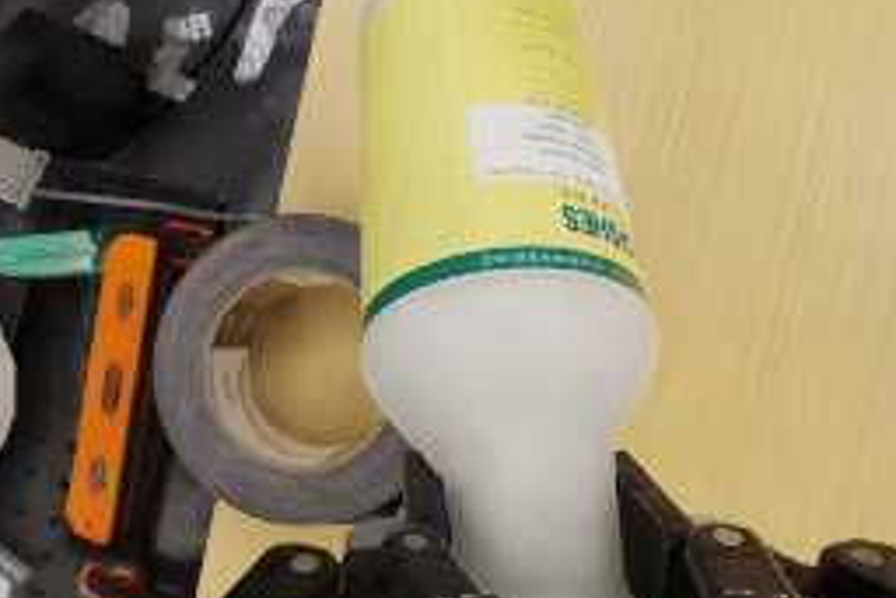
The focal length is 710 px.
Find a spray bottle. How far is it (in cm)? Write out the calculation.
Pixel: (495, 110)
Edges: (364, 308), (646, 304)
Apparent size = sqrt((646 - 364)**2 + (308 - 304)**2) = 282 px
Actual size ~ 6.1 cm
Depth = focal length * actual size / apparent size = 710 * 6.1 / 282 = 15.4 cm
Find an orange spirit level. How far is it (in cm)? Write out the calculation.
Pixel: (92, 494)
Edges: (96, 541), (146, 237)
Apparent size = sqrt((146 - 96)**2 + (541 - 237)**2) = 308 px
Actual size ~ 19.3 cm
Depth = focal length * actual size / apparent size = 710 * 19.3 / 308 = 44.5 cm
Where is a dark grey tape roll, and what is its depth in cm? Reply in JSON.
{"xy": [204, 295], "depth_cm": 29.7}
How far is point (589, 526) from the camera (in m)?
0.14
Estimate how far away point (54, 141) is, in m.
0.45
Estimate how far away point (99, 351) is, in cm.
44.8
